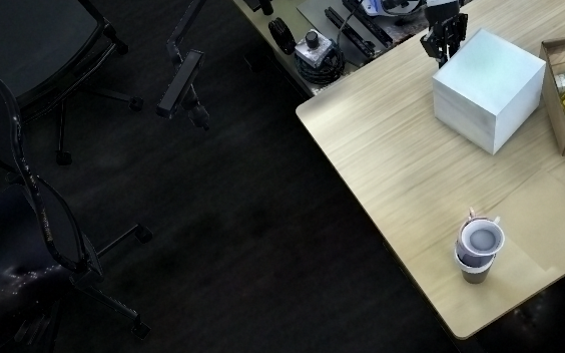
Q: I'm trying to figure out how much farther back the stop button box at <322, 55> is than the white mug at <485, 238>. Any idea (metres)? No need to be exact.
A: 0.6 m.
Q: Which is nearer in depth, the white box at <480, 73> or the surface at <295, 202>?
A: The white box at <480, 73>.
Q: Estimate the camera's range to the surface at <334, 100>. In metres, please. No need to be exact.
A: 1.6 m.
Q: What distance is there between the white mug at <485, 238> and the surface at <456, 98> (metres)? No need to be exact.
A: 0.3 m.
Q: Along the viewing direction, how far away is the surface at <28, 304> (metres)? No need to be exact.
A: 2.1 m.
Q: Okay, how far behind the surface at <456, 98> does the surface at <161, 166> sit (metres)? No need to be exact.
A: 1.4 m.
